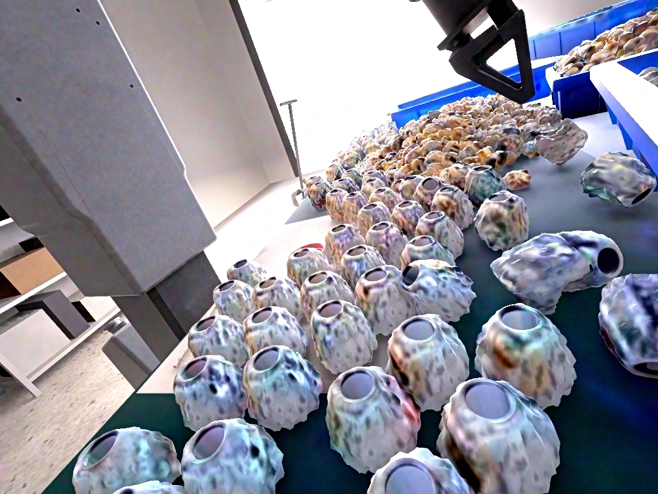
Q: I want to know how far the spot at pixel (498,402) is from the spot at pixel (398,470). (in millimeters)
A: 49
Q: For my depth test, please say which of the spot at pixel (150,477) and the spot at pixel (398,470) is the farther object.
A: spot at pixel (150,477)
Q: depth from camera for the spot at pixel (543,292)
(in millimeters)
A: 166
Q: Need to know the nearer one: the spot at pixel (502,467) or the spot at pixel (637,195).
A: spot at pixel (502,467)
Q: whats closer to the camera the spot at pixel (256,429) or the spot at pixel (498,402)
A: spot at pixel (498,402)
